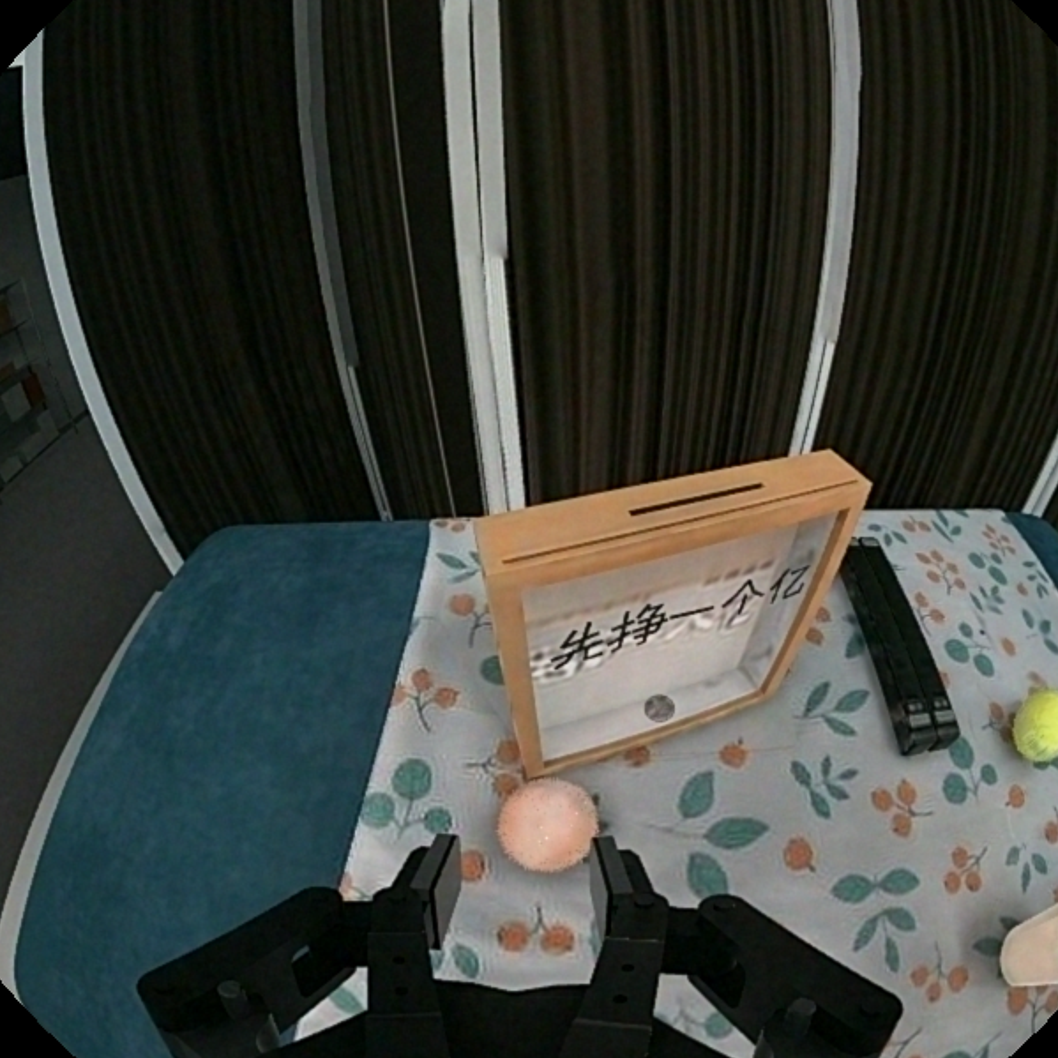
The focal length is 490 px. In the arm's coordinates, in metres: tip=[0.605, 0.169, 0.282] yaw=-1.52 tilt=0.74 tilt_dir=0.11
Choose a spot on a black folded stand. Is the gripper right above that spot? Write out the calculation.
Black folded stand: pixel (905, 654)
Spot straight below the gripper: (550, 917)
Gap right in the image ≈ 0.335 m
Gap up in the image ≈ 0.169 m
Image right, in the arm's axes = (cos(yaw), sin(yaw)) = (cos(-1.52), sin(-1.52)) = (0.051, -0.999)
Image up, in the arm's axes = (-sin(yaw), cos(yaw)) = (0.999, 0.051)
Move = gap right * image right + gap up * image up = 0.335 * (0.051, -0.999) + 0.169 * (0.999, 0.051) = (0.186, -0.326) m
Target = tip + move = (0.605, 0.169) + (0.186, -0.326) = (0.791, -0.157) m
Distance to move = sqrt(0.186^2 + (-0.326)^2) = 0.375 m
Lined up (within 0.02 m)? 0.375 >= 0.02, so no
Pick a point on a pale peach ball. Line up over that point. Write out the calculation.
Pale peach ball: pixel (553, 816)
Spot straight below the gripper: (550, 917)
Gap right in the image ≈ 0.005 m
Gap up in the image ≈ 0.060 m
Image right, in the arm's axes = (cos(yaw), sin(yaw)) = (cos(-1.52), sin(-1.52)) = (0.051, -0.999)
Image up, in the arm's axes = (-sin(yaw), cos(yaw)) = (0.999, 0.051)
Move = gap right * image right + gap up * image up = 0.005 * (0.051, -0.999) + 0.060 * (0.999, 0.051) = (0.060, -0.002) m
Target = tip + move = (0.605, 0.169) + (0.060, -0.002) = (0.665, 0.167) m
Distance to move = sqrt(0.060^2 + (-0.002)^2) = 0.060 m
Lined up to begin with (within 0.02 m)? 0.060 >= 0.02, so no
